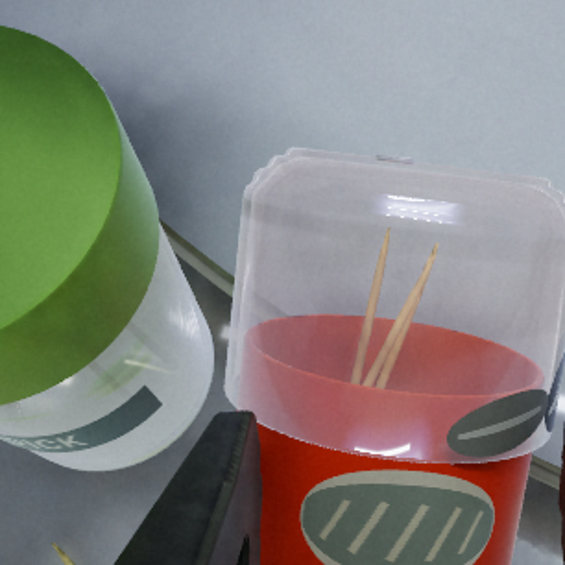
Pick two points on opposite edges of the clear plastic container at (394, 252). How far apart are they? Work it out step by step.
Actual span ~ 3.6 cm
Edges: (377, 457), (421, 162)
Apparent span = sqrt((421 - 377)**2 + (457 - 162)**2) = 298 px
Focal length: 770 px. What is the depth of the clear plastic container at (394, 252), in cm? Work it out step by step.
Depth = focal length * actual span / apparent span = 770 * 3.6 / 298 = 9.3 cm
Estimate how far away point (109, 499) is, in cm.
16.1
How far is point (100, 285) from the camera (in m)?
0.10
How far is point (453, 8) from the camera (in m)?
0.18
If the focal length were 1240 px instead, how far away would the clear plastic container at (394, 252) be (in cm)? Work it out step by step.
Depth = focal length * actual span / apparent span = 1240 * 3.6 / 298 = 15.0 cm
